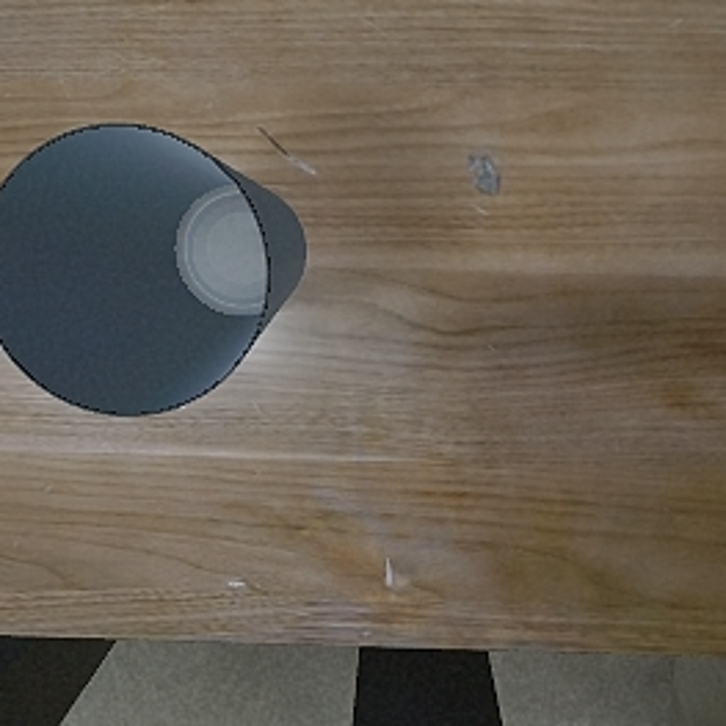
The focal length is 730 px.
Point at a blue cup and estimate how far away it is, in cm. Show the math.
Location: (70, 291)
Edge pixels: (0, 186), (247, 351)
Size in the image = √((247 − 0)² + (351 − 186)²) = 297 px
Actual size ≈ 11.2 cm
Depth = focal length × actual size ÷ size in the image = 730 × 11.2 ÷ 297 = 27.5 cm
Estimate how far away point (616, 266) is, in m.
0.39
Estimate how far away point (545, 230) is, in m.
0.39
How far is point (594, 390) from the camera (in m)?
0.40
